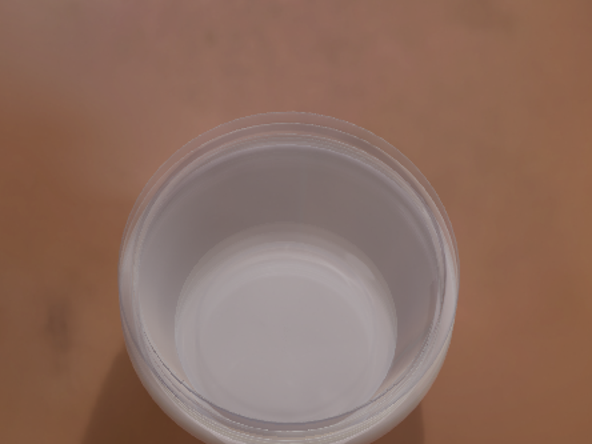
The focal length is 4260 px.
The range from the camera to the clear plastic bowl seen at (334, 226) is 1.53 m.
The direct distance between the clear plastic bowl seen at (334, 226) and point (114, 422) works out to 0.11 m.
Straight-line distance, point (118, 322) to point (514, 155): 0.16 m.
The range from the camera to point (504, 34) is 1.60 m.
